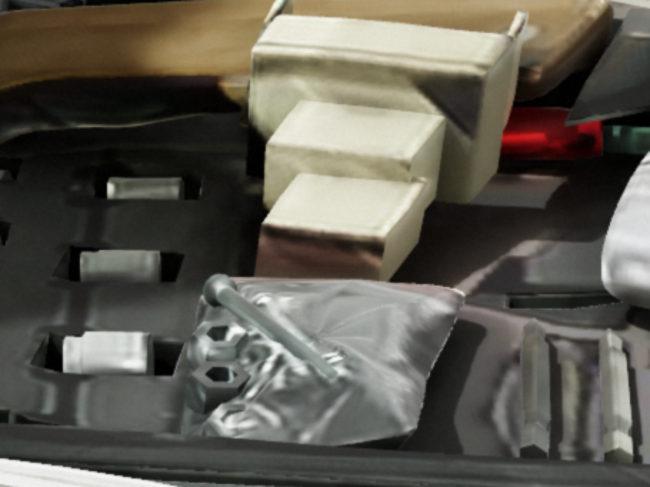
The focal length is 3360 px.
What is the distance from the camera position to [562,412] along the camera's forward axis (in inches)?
23.98

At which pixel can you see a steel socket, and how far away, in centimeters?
[137,266], 65.0 centimeters

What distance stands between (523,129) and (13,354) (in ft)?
0.438

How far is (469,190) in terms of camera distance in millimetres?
667

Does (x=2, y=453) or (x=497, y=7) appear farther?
(x=497, y=7)

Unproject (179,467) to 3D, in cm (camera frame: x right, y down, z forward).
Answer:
(-2.3, 3.5, 52.9)

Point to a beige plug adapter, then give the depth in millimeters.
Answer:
(349, 190), 646 millimeters

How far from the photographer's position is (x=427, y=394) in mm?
612

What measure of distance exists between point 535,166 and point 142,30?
0.087 meters

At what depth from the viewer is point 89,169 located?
693mm

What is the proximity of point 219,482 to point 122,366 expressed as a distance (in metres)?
0.088

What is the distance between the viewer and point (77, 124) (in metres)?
0.696

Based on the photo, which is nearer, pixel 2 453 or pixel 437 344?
pixel 2 453

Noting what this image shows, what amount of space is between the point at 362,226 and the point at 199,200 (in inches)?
2.14

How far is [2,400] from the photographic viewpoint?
602 mm

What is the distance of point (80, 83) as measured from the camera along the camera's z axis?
0.690 meters

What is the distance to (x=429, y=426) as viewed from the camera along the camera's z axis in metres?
0.601

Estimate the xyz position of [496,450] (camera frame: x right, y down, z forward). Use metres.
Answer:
(0.030, 0.037, 0.594)

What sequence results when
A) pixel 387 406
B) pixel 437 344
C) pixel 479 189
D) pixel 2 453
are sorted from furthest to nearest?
pixel 479 189, pixel 437 344, pixel 387 406, pixel 2 453
